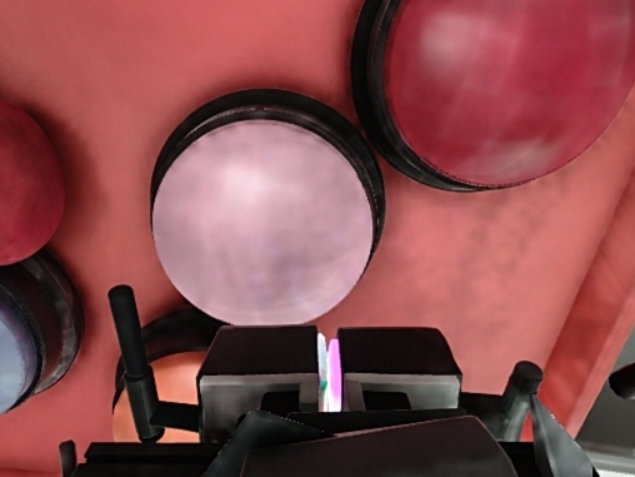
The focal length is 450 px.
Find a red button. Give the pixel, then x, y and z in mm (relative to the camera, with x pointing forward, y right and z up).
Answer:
[519, 46], at (120, 53, 50)

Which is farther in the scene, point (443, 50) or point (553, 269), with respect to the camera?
point (553, 269)

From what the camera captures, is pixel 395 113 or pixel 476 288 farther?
pixel 476 288

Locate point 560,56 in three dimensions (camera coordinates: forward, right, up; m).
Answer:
(0.121, 0.064, 0.048)

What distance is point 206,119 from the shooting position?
0.153 metres

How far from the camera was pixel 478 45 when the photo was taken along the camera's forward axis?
121mm

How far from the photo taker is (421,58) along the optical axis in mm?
125

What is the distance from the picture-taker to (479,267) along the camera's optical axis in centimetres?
19.0

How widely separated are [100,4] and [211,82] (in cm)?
4.3

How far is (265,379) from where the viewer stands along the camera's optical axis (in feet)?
0.305

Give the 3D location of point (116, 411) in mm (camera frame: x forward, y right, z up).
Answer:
(171, -78, -67)

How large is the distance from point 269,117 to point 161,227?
0.049 metres

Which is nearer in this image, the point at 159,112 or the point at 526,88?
the point at 526,88

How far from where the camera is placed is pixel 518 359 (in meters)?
0.208

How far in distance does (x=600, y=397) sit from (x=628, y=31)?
0.743 feet

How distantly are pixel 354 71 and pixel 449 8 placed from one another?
0.039 meters

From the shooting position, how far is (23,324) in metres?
0.164

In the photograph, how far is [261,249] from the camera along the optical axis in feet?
0.456

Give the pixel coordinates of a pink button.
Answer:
(226, 213)
